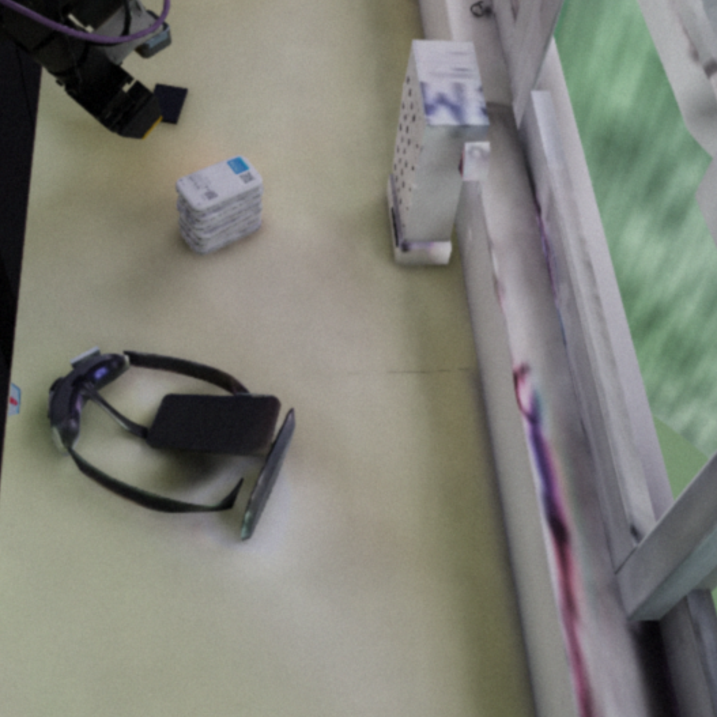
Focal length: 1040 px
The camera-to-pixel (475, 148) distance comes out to 4 ft.
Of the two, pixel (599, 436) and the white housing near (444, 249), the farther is the white housing near (444, 249).
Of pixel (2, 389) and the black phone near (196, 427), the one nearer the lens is the black phone near (196, 427).
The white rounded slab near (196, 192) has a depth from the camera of 4 ft.
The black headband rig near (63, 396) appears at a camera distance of 4 ft.
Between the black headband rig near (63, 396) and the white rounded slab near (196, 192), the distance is 1 ft.
